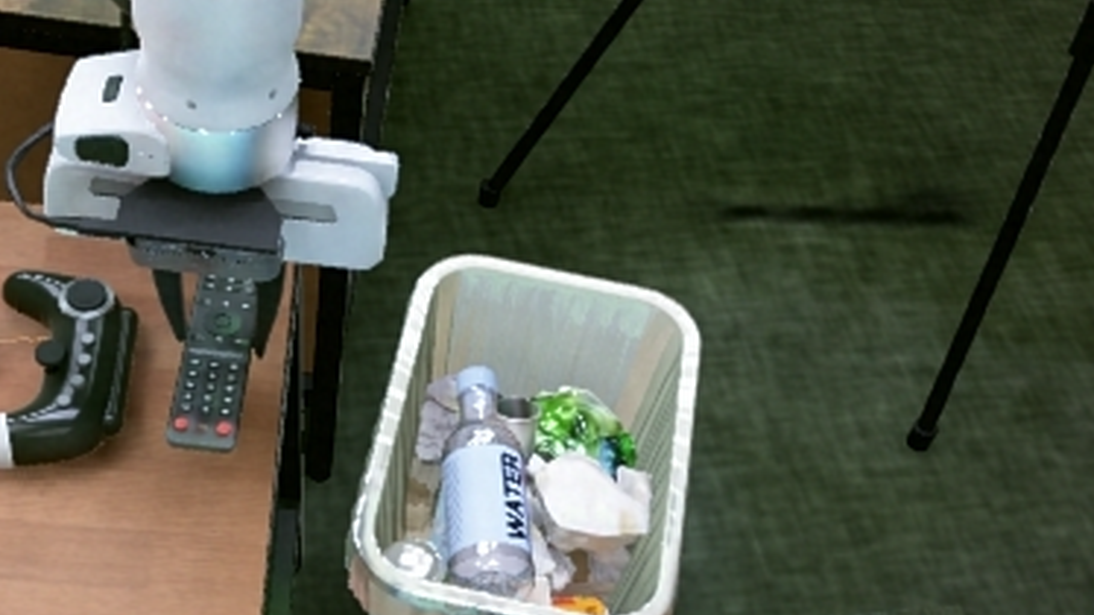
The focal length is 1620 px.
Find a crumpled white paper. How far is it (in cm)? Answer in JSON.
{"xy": [621, 516], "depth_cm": 122.8}
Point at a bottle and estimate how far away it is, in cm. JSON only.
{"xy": [478, 552], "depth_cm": 119.3}
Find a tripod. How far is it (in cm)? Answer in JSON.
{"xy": [1092, 45], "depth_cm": 140.7}
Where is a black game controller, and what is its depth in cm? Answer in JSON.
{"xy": [97, 411], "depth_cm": 105.4}
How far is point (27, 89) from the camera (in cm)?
175.2
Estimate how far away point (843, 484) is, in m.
1.68
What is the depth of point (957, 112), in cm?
207.9
